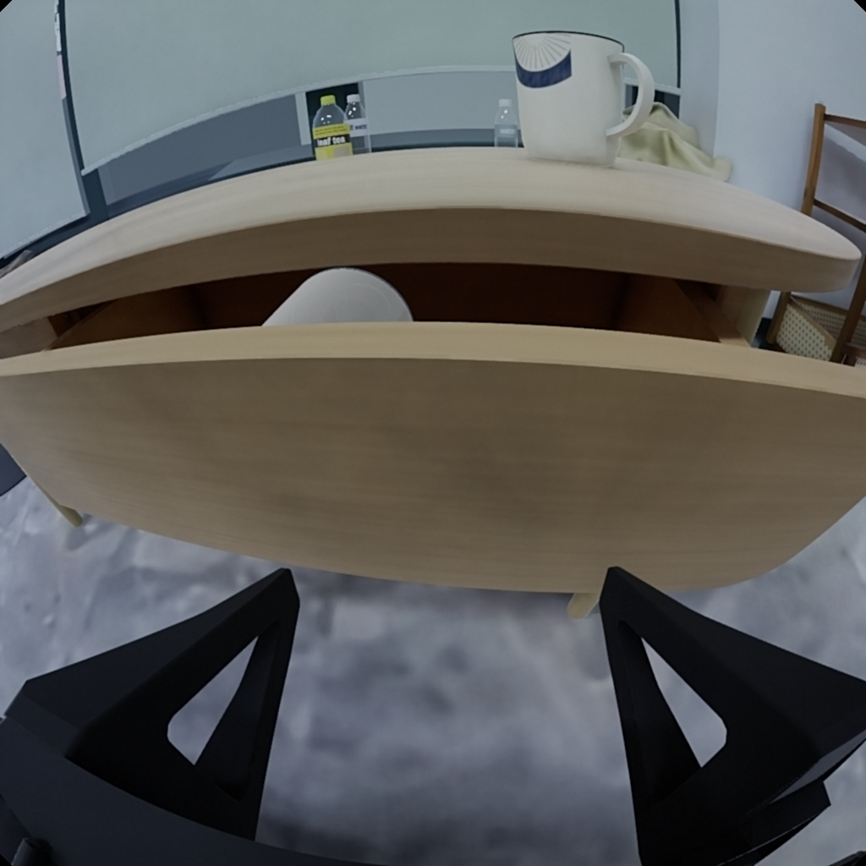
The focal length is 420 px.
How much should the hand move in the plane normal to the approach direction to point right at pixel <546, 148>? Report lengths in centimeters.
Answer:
6.5 right / 16.7 up
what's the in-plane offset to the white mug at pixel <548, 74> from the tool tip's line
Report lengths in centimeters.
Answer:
6.3 right / 21.6 up
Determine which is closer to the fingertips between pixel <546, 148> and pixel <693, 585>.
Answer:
pixel <693, 585>
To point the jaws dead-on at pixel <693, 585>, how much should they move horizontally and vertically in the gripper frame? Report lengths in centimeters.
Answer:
10.5 right / 3.6 down
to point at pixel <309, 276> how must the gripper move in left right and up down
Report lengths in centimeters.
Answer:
9.9 left / 7.6 up
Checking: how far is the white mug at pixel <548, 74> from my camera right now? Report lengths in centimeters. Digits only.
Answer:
18.9
